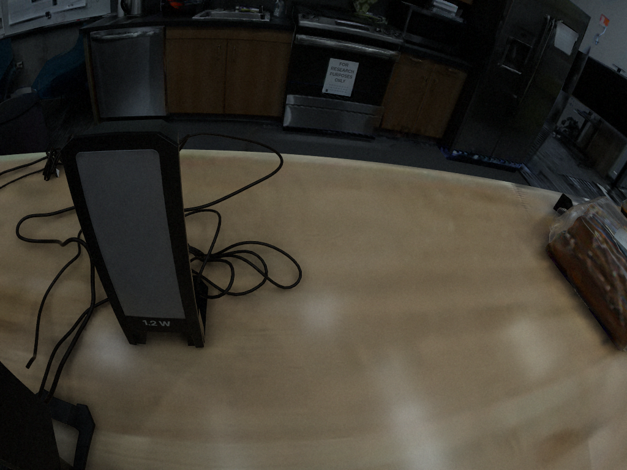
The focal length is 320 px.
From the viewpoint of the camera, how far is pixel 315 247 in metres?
0.33

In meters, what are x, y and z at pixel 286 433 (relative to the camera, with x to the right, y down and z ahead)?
(-0.020, 0.142, 0.202)

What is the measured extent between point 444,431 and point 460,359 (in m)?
0.07

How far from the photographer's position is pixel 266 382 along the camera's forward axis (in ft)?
0.74

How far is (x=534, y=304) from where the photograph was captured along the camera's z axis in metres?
0.33

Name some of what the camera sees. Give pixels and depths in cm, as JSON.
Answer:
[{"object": "black speaker cable", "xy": [197, 208], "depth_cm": 26.4}, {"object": "coiled black cable", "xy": [196, 251], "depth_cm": 29.6}, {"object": "tangled speaker cable", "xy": [54, 161], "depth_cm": 33.0}]

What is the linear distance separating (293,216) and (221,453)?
0.25 metres

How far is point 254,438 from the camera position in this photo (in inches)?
7.68

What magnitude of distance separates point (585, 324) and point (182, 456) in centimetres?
47.6

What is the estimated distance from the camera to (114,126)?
5.31 inches

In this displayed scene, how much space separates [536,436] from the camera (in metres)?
0.21

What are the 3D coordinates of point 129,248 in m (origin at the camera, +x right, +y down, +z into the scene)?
(-0.104, 0.007, 0.163)

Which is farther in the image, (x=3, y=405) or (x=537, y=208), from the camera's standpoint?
(x=537, y=208)

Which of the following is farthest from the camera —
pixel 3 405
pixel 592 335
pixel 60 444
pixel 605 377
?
pixel 592 335

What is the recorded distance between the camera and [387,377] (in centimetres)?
24.5

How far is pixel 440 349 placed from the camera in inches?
10.59

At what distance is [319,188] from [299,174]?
3.6 centimetres

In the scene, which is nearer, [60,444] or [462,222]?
[60,444]
